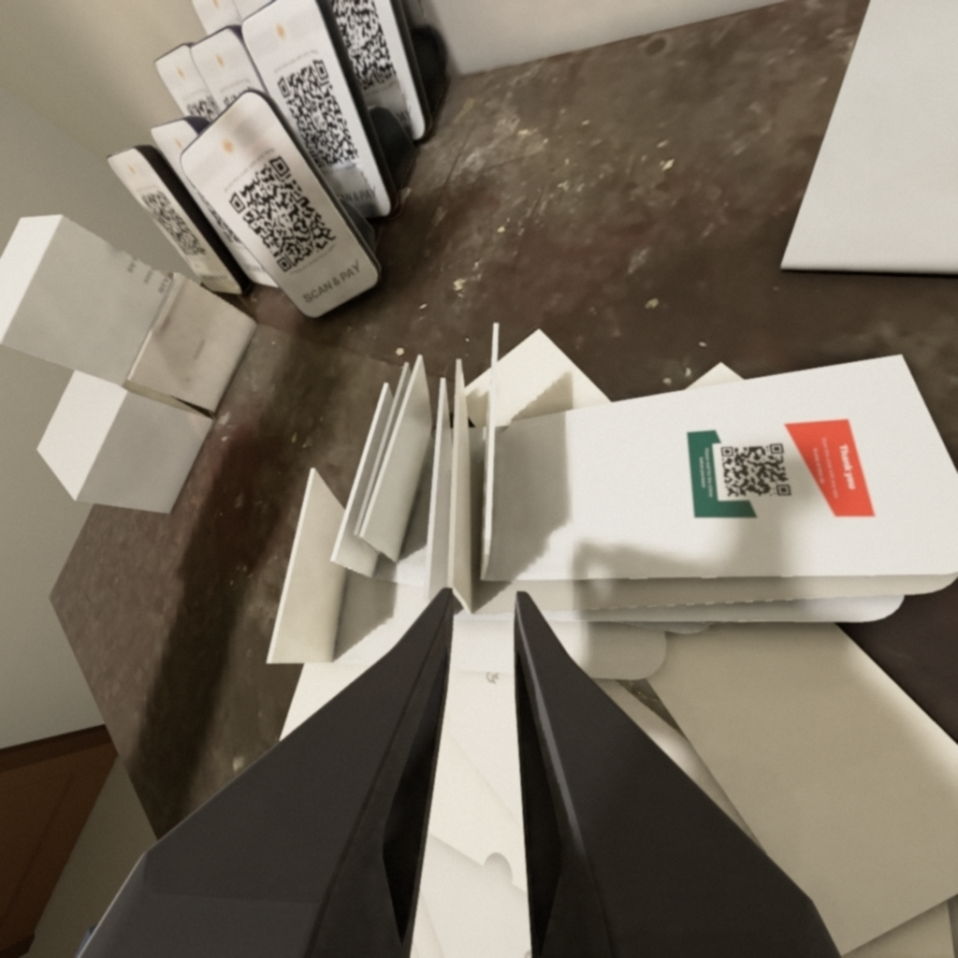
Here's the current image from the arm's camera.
Please estimate the fingertips' distance from the white qr stand at pixel (741, 457).
About 156 mm straight-line.
Determine how far the end effector tips are from the qr payment stand at pixel (313, 270).
Roughly 384 mm.
how to center the jaws on the spot at (607, 72)? left or right, up or down, how much
Adjust 87 mm right and 234 mm up.
Side offset from my fingertips to the spot at (772, 615)?
Looks like 121 mm right.
How far must you still advance to be level with the spot at (886, 380)?
107 mm or so.
